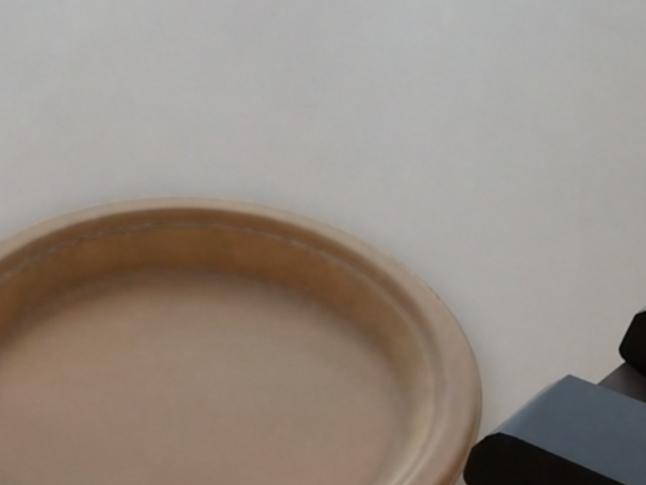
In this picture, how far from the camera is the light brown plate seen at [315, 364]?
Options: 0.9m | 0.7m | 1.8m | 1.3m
1.3m
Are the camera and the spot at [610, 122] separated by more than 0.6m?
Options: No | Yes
Yes
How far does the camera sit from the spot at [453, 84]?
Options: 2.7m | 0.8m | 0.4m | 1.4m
1.4m
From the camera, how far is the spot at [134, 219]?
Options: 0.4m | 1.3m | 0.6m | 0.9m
1.3m
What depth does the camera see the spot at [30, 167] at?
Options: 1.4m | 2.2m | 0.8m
1.4m
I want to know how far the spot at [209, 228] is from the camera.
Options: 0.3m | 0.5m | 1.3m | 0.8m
1.3m
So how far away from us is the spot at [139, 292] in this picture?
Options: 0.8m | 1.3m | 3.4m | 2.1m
1.3m
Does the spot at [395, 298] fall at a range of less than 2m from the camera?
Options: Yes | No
Yes
